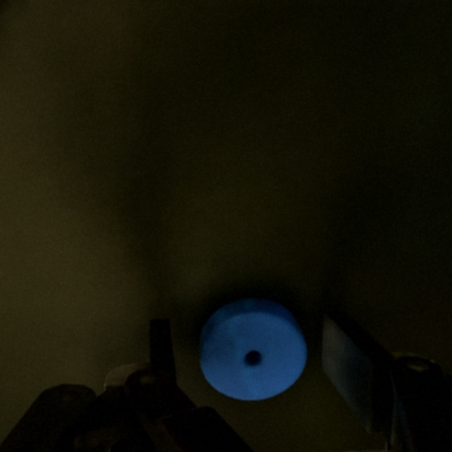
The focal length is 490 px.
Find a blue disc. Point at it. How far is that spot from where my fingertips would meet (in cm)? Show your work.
Where the fingertips would meet: at (247, 336), depth ≈ 16.9 cm
Blue disc: at (263, 336), depth ≈ 16.1 cm
Forward = object depth − fingertip depth = 16.1 − 16.9 = -0.8 cm
Right of the fingertips ≈ 0.4 cm
Down from the fingertips ≈ -0.2 cm
Distance = √(forward² + right² + down²) = √((-0.8)² + 0.4² + (-0.2)²) = 0.9 cm
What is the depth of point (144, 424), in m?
0.106
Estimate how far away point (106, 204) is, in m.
0.155
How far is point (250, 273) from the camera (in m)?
0.166
